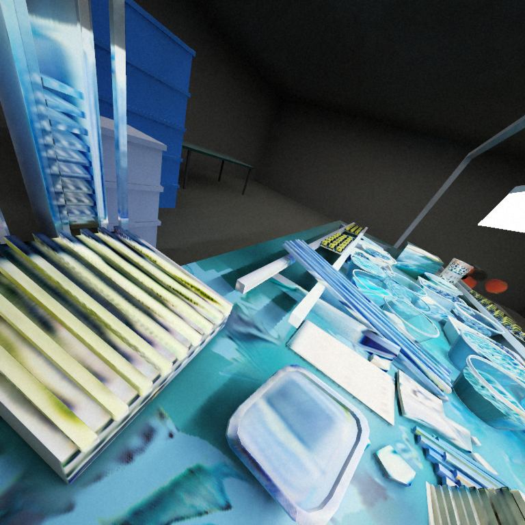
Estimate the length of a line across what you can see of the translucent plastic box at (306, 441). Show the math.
Real size ~ 13.7 cm
Edges: (261, 484), (349, 402)
Size in pixels = sqrt((349 - 261)**2 + (484 - 402)**2) = 120 px
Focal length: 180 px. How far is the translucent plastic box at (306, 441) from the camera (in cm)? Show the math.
Depth = focal length * real size / size in pixels = 180 * 13.7 / 120 = 20.6 cm
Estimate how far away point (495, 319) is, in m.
0.757
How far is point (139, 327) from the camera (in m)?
0.227
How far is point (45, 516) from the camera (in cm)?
14.2
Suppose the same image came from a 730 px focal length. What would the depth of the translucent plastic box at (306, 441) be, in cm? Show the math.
Depth = focal length * real size / size in pixels = 730 * 13.7 / 120 = 83.3 cm
